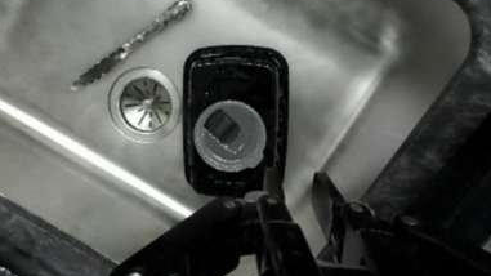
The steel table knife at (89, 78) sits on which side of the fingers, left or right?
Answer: left
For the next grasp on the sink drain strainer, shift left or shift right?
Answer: left
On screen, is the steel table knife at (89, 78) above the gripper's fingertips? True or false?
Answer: True.
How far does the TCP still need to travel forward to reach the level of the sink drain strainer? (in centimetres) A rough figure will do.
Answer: 26
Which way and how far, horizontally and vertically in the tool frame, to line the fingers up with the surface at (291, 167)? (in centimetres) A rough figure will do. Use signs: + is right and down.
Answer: 4, 8
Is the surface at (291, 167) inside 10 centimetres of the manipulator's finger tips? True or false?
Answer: False.
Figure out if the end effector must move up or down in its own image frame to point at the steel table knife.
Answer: up
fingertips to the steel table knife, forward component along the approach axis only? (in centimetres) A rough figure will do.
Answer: 23
